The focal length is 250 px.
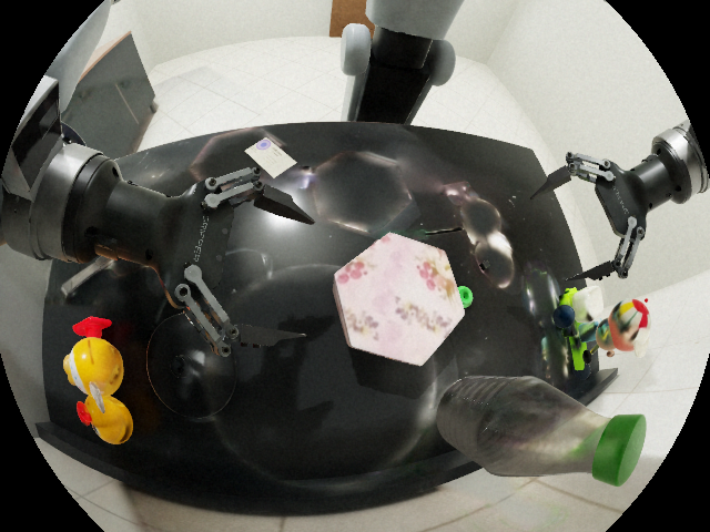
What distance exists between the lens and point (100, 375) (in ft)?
0.592

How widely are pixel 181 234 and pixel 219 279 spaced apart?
4.0cm

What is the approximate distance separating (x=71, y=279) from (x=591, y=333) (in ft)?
3.173

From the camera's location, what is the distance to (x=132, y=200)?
0.103 meters

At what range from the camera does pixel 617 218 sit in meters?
0.150

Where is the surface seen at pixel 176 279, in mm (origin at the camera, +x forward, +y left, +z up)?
(127, 109, -8)

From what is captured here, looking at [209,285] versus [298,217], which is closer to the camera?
[209,285]

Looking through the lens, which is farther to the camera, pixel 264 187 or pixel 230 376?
pixel 230 376

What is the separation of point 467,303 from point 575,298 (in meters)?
0.225

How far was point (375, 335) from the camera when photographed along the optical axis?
248 millimetres

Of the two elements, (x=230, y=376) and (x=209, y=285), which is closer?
(x=209, y=285)

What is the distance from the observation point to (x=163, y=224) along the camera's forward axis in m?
0.118

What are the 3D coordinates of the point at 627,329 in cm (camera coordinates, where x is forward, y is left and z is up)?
(20.8, -40.9, -9.6)

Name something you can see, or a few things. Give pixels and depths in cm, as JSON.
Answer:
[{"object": "translucent bottle", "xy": [489, 418], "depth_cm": 18.4}, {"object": "yellow duck toy", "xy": [99, 370], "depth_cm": 18.1}, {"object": "floral hexagonal box lid", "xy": [406, 278], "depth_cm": 27.1}, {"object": "white paper card", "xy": [270, 163], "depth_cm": 38.1}]

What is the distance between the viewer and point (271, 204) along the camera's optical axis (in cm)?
20.0

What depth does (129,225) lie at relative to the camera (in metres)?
0.101

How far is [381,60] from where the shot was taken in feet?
1.452

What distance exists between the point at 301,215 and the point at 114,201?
0.506 feet
